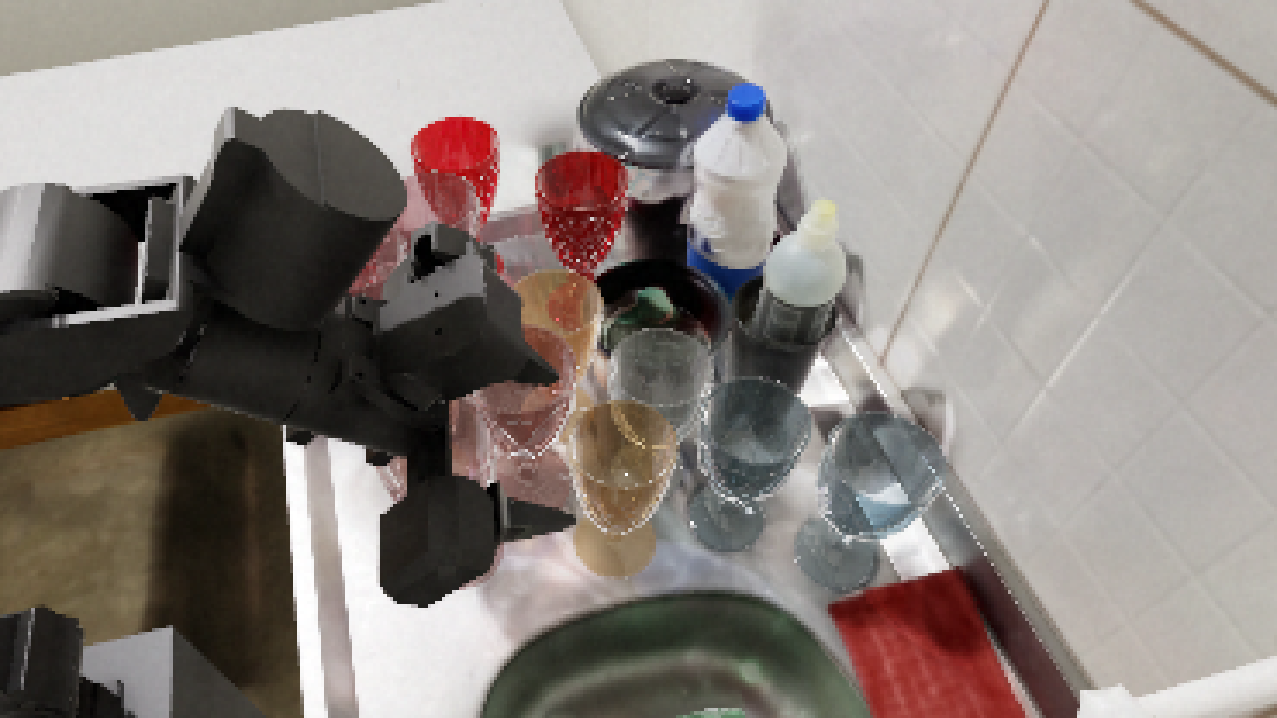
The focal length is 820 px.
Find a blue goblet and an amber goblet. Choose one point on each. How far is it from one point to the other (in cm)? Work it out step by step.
Blue goblet: pixel (754, 453), depth ≈ 66.6 cm
Amber goblet: pixel (622, 464), depth ≈ 66.3 cm
Offset across the image ≈ 10.7 cm
Depth offset = 66.6 − 66.3 = 0.3 cm
Total distance = √(offset across the image² + depth offset²) = √(10.7² + 0.3²) = 10.7 cm
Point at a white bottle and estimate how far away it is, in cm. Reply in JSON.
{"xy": [747, 160], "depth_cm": 67.2}
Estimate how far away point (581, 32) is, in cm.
148.9
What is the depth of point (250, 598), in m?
1.732
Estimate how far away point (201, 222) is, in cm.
28.8
